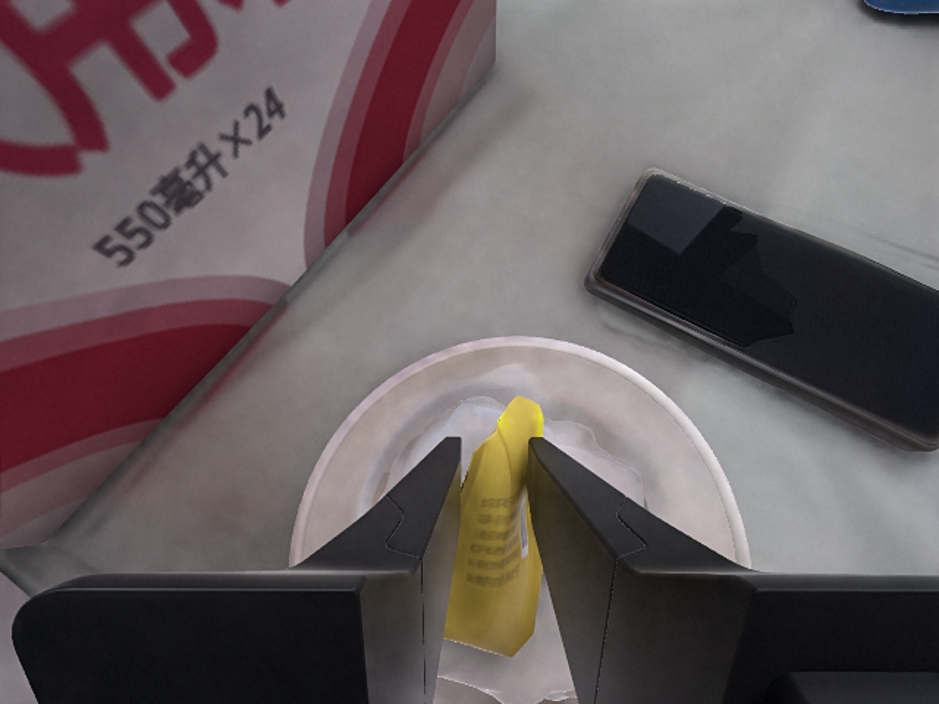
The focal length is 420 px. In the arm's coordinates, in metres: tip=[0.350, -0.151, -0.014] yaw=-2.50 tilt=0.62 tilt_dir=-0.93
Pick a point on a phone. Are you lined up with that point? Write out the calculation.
Phone: at (699, 261)
Where the gripper would land if it went straight down: (485, 461)
Error right in the image ≈ 0.105 m
Error up in the image ≈ 0.096 m
Image right, in the arm's axes = (cos(yaw), sin(yaw)) = (cos(-2.50), sin(-2.50)) = (-0.801, -0.598)
Image up, in the arm's axes = (-sin(yaw), cos(yaw)) = (0.598, -0.801)
Move = error right · image right + error up · image up = 0.105 · (-0.801, -0.598) + 0.096 · (0.598, -0.801) = (-0.027, -0.140) m
New position = tip + move = (0.350, -0.151) + (-0.027, -0.140) = (0.323, -0.291) m
Distance to move = √((-0.027)² + (-0.140)²) = 0.143 m
Lined up (within 0.02 m)? 0.143 ≥ 0.02, so no
